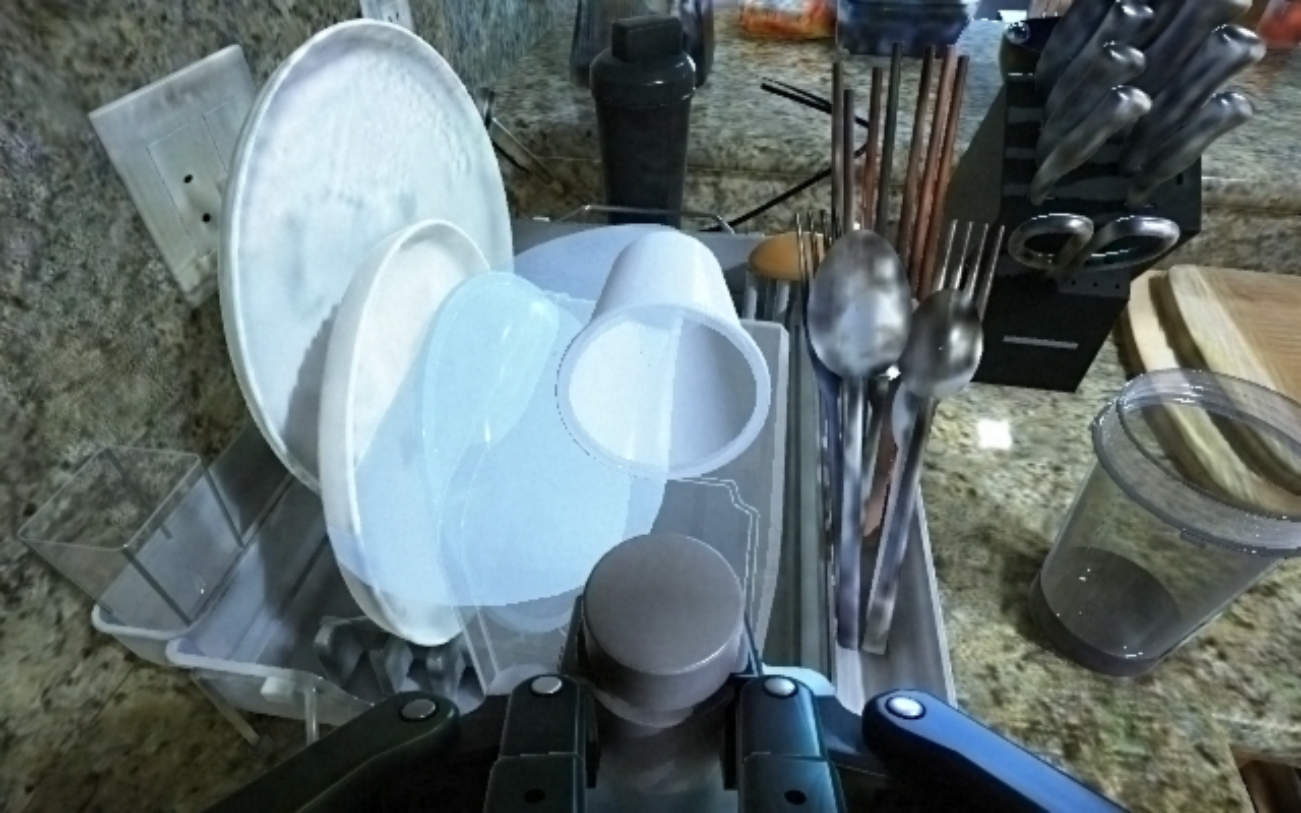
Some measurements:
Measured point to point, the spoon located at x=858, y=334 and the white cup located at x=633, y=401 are 101 millimetres apart.
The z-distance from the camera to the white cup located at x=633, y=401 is 299 millimetres.
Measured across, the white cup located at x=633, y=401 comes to 72 millimetres.
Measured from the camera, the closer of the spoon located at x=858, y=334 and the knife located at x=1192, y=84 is the spoon.
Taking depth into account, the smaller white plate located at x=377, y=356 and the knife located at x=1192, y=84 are 451 millimetres apart.
